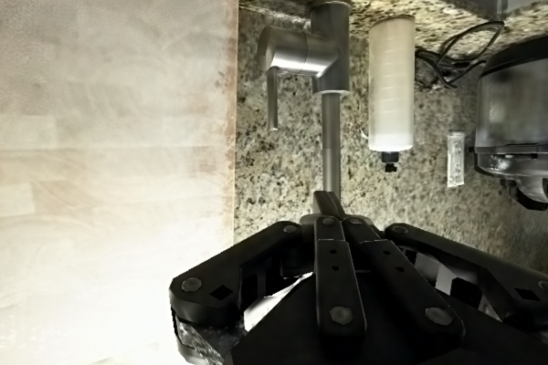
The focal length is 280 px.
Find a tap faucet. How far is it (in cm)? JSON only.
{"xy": [323, 63], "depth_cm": 32.6}
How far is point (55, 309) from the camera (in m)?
0.249
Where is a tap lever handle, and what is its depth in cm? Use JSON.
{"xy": [279, 54], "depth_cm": 29.6}
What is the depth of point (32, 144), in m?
0.211
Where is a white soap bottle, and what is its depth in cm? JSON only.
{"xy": [393, 50], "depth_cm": 37.7}
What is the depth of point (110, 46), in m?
0.219
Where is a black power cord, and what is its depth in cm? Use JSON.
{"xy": [464, 62], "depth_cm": 54.7}
